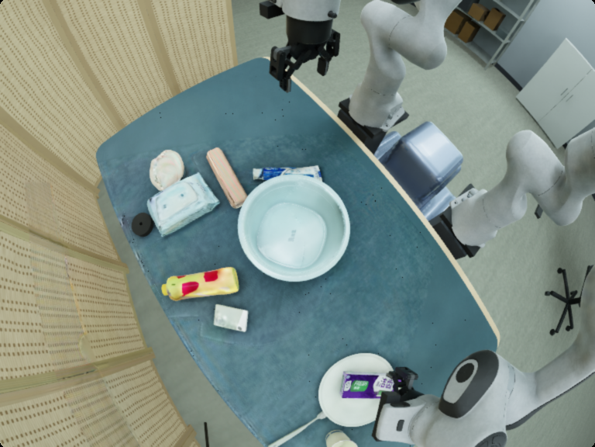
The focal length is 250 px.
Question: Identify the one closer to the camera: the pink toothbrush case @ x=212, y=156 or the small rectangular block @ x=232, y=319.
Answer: the small rectangular block

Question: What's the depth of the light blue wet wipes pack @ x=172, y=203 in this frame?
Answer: 59.9 cm

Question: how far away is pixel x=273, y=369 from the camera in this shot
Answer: 54.3 cm

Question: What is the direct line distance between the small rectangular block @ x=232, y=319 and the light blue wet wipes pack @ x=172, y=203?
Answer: 32.5 cm

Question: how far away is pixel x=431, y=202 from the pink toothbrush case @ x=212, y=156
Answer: 99.9 cm

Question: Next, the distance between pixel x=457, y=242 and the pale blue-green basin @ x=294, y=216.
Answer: 51.5 cm

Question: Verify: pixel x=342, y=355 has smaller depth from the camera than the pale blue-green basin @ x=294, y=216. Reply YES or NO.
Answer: YES

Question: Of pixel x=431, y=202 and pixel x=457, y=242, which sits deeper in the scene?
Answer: pixel x=431, y=202

